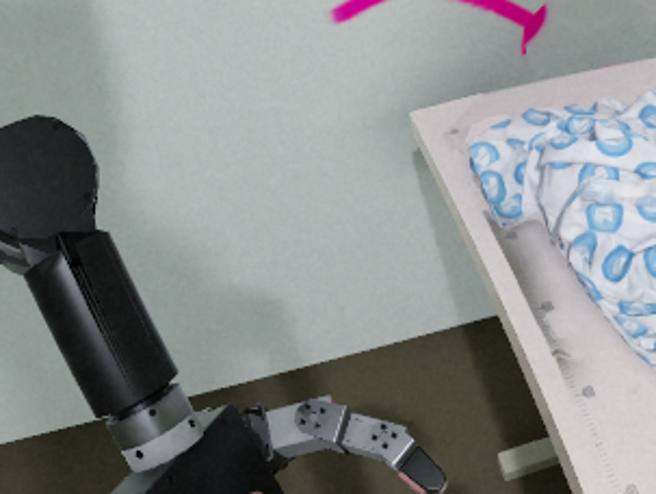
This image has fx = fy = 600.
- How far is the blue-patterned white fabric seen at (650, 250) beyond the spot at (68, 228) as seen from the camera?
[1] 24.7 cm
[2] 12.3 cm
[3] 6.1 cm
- 1
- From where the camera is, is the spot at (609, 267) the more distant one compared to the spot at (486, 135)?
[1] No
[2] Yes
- 1
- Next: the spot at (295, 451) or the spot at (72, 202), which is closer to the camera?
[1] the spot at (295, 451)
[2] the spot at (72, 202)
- 2
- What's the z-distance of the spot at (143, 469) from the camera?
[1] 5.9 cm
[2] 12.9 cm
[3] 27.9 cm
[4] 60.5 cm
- 3
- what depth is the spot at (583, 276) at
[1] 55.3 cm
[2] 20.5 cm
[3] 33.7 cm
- 1
